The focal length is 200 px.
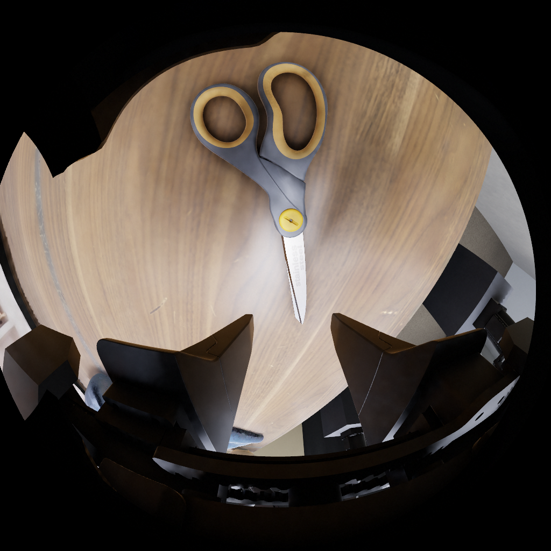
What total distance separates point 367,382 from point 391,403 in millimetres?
17

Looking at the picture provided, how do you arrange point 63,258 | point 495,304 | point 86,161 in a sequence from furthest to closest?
point 495,304
point 63,258
point 86,161

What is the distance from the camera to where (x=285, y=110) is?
0.318ft

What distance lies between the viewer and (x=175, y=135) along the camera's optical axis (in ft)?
0.34

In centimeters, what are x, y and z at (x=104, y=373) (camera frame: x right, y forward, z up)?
(-37.9, 28.9, -21.8)

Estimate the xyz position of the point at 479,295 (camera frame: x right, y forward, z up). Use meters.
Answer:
(0.319, 0.194, -0.031)

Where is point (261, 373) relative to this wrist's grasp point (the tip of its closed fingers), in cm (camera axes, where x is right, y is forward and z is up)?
(-2.8, 12.9, -10.1)

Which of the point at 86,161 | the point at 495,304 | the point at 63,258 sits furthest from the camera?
the point at 495,304

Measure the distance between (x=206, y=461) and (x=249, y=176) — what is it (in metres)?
0.13

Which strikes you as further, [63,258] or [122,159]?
[63,258]

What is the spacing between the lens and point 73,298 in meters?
0.18

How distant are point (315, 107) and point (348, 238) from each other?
9.9cm

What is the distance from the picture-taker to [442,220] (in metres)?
0.13

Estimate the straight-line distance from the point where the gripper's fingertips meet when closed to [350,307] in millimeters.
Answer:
94

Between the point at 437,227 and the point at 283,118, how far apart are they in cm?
15.8

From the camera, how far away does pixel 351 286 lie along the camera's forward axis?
0.551 ft

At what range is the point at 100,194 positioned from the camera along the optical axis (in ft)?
0.38

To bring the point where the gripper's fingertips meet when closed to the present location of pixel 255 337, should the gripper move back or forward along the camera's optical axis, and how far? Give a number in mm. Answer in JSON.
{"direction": "forward", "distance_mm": 90}

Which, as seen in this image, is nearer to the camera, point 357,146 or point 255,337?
point 357,146

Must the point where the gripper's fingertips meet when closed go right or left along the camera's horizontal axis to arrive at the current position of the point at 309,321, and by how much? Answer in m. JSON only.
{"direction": "right", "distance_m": 0.023}

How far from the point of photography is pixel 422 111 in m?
0.09

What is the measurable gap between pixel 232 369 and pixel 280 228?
91 millimetres

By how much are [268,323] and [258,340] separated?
0.03m

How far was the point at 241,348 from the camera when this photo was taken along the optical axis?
0.08m

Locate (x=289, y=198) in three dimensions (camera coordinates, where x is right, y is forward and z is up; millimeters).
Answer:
(9, 118, 48)

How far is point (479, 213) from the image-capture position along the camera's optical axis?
0.91 metres
